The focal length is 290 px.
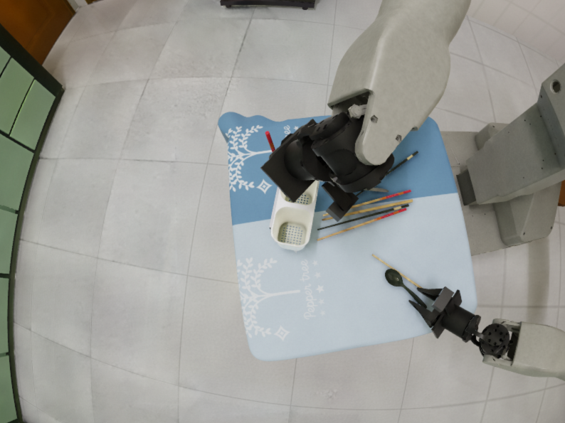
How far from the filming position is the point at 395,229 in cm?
65.3

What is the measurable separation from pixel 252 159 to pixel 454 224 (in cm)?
53.7

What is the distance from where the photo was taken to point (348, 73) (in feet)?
0.87

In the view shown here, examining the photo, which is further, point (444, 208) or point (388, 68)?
point (444, 208)

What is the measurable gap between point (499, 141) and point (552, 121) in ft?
0.80

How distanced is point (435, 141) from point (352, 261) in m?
0.42

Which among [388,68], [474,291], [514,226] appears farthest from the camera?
[514,226]

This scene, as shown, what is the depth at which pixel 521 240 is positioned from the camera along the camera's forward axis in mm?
782

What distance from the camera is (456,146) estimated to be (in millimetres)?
982

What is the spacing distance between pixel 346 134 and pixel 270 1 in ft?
5.61

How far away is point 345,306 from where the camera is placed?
0.61 metres

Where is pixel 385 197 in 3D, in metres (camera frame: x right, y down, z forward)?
(0.246, -0.037, 0.665)

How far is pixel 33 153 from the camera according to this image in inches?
50.11

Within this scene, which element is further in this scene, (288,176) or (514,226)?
(514,226)

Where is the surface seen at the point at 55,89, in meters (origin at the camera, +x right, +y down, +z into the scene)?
(-1.441, -0.796, 1.336)

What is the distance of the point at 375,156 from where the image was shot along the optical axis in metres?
0.23

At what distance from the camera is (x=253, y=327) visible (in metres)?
0.61
